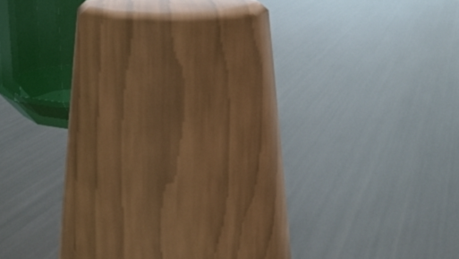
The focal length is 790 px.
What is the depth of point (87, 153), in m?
0.089
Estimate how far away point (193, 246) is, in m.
0.087
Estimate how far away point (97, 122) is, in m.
0.087
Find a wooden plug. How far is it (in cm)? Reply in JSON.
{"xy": [155, 82], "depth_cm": 8.3}
